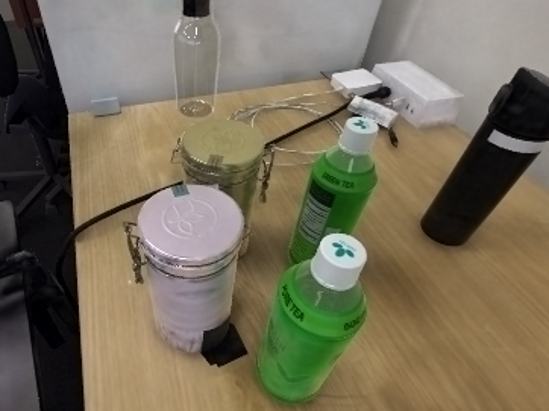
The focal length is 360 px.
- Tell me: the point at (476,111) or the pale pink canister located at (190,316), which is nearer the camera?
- the pale pink canister located at (190,316)
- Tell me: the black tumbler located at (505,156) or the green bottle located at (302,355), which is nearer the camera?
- the green bottle
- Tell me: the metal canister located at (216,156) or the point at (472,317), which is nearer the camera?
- the metal canister located at (216,156)
